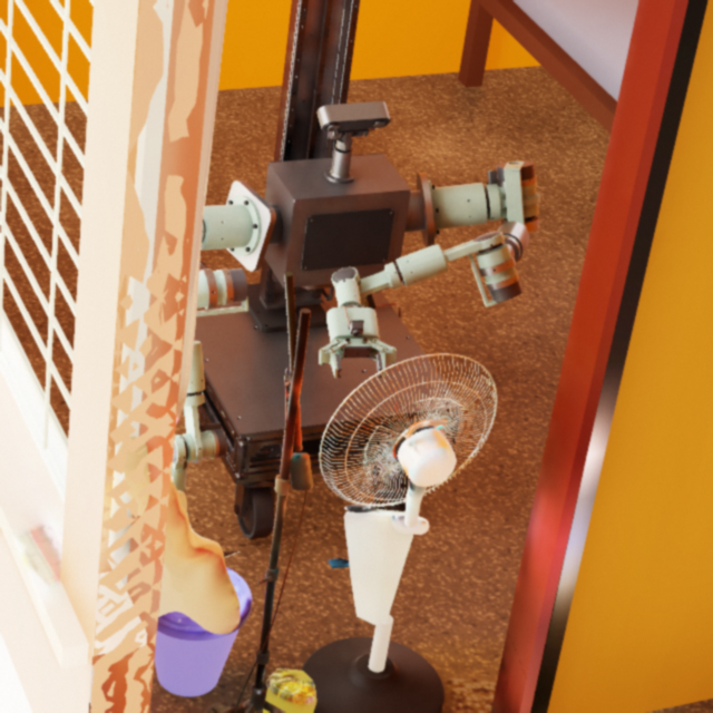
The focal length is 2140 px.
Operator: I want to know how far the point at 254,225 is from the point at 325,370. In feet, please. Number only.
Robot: 1.6
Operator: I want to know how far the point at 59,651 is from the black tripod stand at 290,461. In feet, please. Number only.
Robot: 1.8
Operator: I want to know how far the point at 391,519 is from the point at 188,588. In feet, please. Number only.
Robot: 1.6
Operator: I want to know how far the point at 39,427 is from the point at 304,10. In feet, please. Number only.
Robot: 3.5
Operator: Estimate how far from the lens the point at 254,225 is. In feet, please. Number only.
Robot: 14.9
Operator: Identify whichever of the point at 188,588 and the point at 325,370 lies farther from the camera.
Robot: point at 325,370
